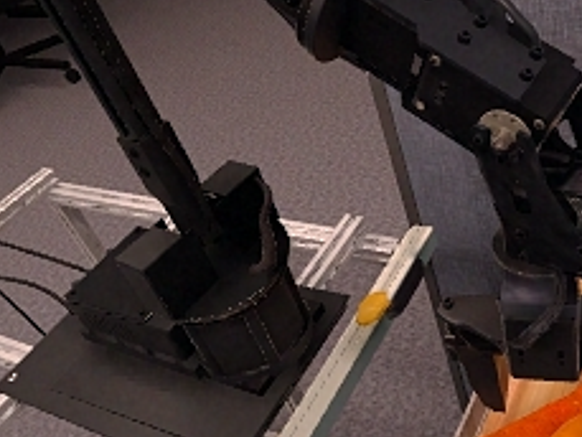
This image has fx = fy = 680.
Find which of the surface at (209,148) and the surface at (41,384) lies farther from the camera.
surface at (209,148)
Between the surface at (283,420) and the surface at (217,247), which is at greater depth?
surface at (283,420)
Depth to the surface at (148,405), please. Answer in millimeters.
533
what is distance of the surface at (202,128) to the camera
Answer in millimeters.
2213
